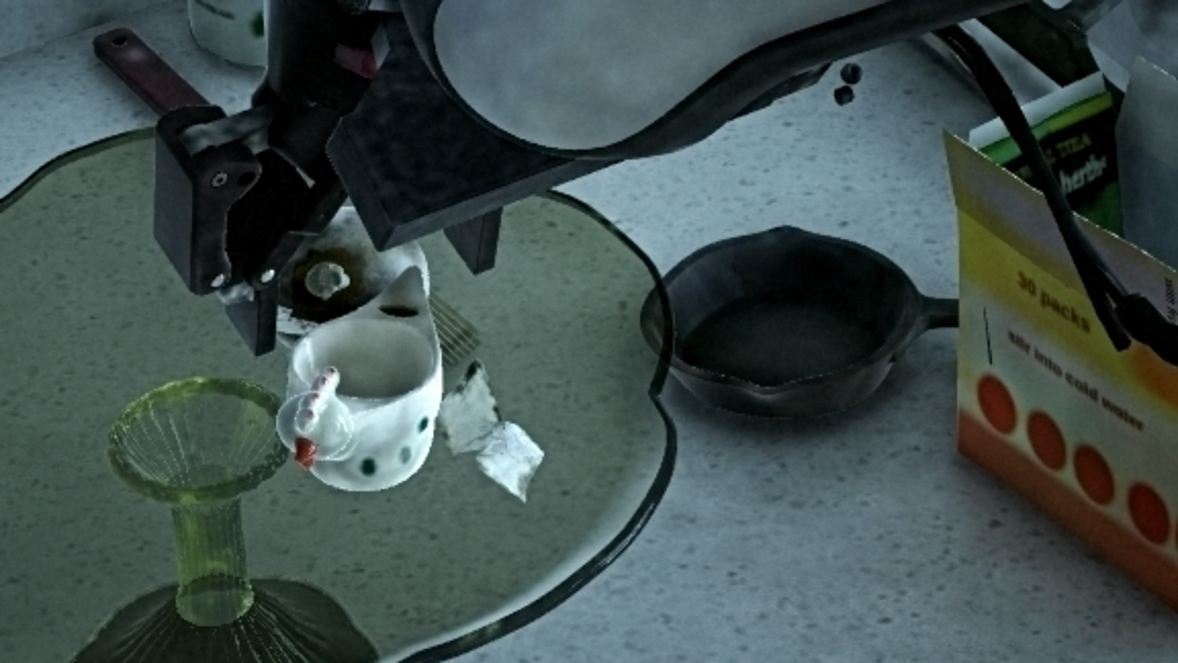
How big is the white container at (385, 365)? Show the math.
Real size ≈ 5.9 cm
Edge pixels: (358, 309), (358, 490)
Size in the image = 490 − 309 = 181 px
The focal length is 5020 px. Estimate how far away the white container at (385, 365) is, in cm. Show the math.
Distance from the camera = focal length × real size / size in the image = 5020 × 5.9 / 181 = 163.6 cm
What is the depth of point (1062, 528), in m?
1.694
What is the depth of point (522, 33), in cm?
128.0
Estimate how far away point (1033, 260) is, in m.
1.635
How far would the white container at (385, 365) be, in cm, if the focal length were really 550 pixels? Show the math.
Distance from the camera = focal length × real size / size in the image = 550 × 5.9 / 181 = 17.9 cm
